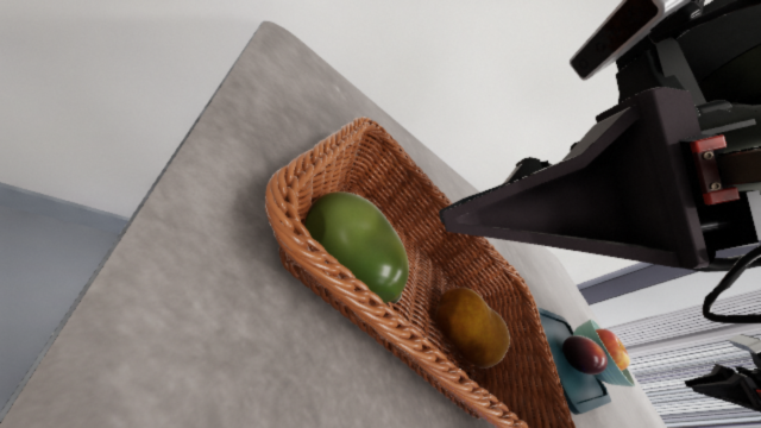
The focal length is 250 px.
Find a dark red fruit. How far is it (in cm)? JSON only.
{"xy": [584, 358], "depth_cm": 43.5}
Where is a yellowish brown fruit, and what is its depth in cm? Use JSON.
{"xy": [478, 342], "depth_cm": 21.1}
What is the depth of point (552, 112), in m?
0.582
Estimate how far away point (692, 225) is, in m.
0.080
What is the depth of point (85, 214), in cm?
64.4
